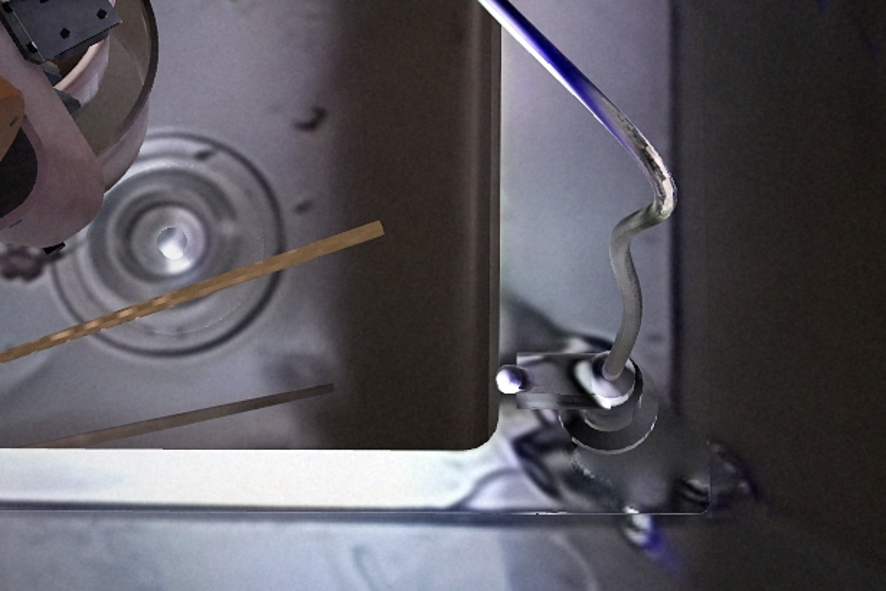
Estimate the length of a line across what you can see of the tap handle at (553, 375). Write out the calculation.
Actual span ≈ 2.1 cm
Opposite edges: (553, 353), (553, 409)
Span in the image = 409 - 353 = 56 px
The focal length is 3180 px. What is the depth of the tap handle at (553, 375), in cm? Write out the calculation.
Distance = focal length * actual span / span in the image = 3180 * 2.1 / 56 = 119.2 cm
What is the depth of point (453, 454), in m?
1.252
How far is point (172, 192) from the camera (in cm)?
150.4
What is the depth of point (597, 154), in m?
1.291
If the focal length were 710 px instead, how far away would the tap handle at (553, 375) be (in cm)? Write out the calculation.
Distance = focal length * actual span / span in the image = 710 * 2.1 / 56 = 26.6 cm
